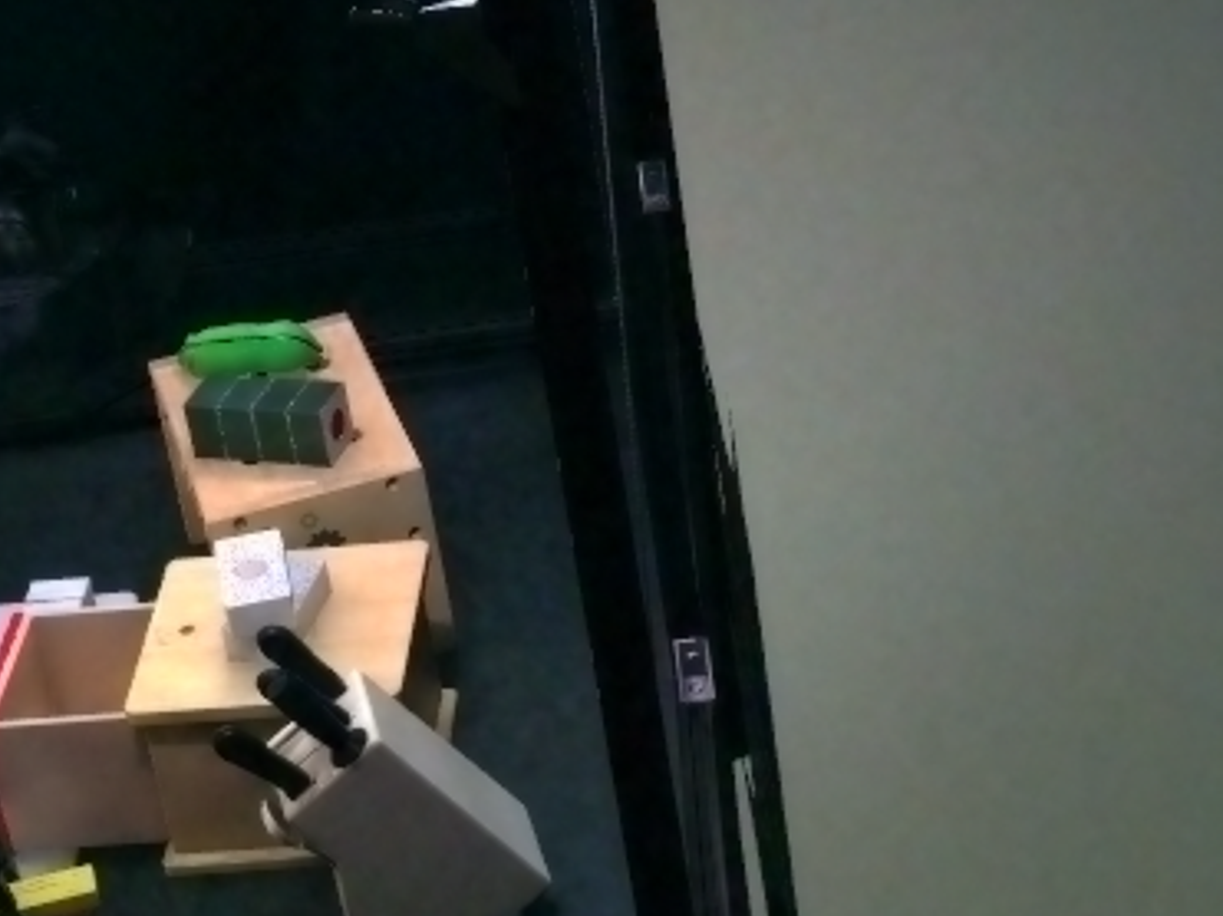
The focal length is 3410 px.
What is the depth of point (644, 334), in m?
1.804
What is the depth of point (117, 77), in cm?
243.5
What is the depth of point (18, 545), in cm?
218.1
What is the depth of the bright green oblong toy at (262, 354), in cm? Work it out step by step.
Actual size ≈ 8.3 cm
Opposite edges: (178, 361), (315, 350)
Size in pixels = sqrt((315 - 178)^2 + (361 - 350)^2) = 137 px
Depth = focal length * actual size / size in pixels = 3410 * 8.3 / 137 = 206.6 cm
